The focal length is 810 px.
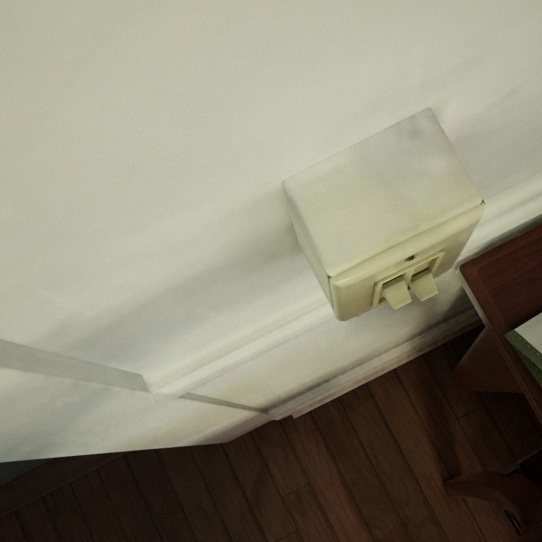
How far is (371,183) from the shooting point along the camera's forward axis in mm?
332

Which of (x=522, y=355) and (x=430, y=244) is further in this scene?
(x=522, y=355)

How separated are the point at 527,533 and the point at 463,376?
696 mm

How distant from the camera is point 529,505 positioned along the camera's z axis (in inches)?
29.26

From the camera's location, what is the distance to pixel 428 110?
335 millimetres

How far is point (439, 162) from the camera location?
33.1cm

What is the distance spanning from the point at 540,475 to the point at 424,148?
0.778 metres

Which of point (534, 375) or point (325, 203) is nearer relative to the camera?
point (325, 203)

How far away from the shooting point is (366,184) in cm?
33.2

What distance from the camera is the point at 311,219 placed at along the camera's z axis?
33.1 cm

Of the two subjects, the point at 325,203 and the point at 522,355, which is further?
the point at 522,355

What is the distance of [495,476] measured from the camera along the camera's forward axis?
1.092 m

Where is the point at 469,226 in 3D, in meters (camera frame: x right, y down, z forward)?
(0.081, -0.018, 0.332)

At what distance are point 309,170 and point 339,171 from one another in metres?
0.012

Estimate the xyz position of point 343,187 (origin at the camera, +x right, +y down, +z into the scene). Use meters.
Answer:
(0.029, -0.034, 0.333)

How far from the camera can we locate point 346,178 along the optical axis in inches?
13.11
